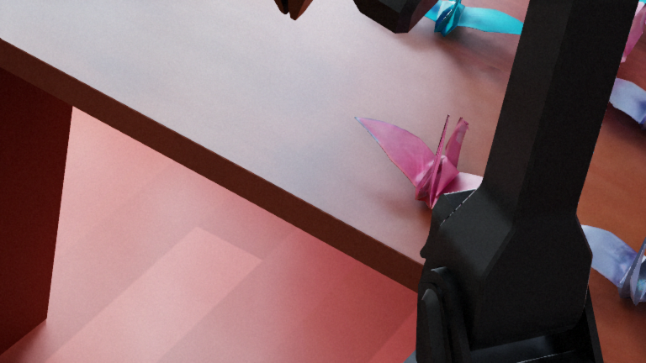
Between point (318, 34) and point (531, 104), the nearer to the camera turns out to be point (531, 104).
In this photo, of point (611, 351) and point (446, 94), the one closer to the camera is point (611, 351).
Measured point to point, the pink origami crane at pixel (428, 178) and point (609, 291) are 13 cm apart.
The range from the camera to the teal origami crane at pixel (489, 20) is 141 cm.
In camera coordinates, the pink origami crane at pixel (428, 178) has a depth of 125 cm.
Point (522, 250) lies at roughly 100 cm from the camera.
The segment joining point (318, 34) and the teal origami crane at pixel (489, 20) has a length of 12 cm.
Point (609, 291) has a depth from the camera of 123 cm.
